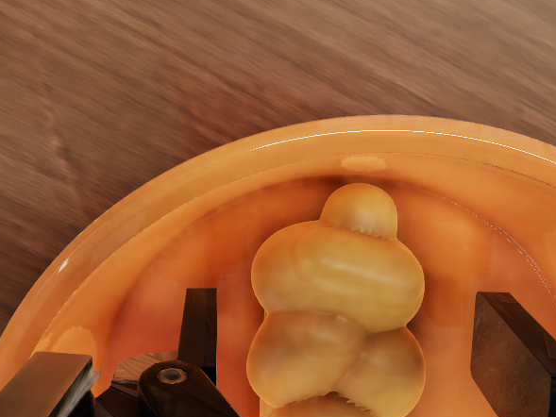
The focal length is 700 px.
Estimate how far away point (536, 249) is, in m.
0.165
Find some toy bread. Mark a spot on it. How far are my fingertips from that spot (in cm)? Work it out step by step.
Where the fingertips would meet: pixel (340, 319), depth ≈ 16.6 cm
Toy bread: pixel (347, 400), depth ≈ 15.1 cm
Ahead = object depth - fingertip depth = 15.1 - 16.6 = -1.5 cm
Right of the fingertips ≈ -0.1 cm
Down from the fingertips ≈ 1.4 cm
Straight-line distance = √(ahead² + right² + down²) = √((-1.5)² + (-0.1)² + 1.4²) = 2.1 cm
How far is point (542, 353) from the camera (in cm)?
13.0
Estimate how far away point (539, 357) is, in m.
0.129
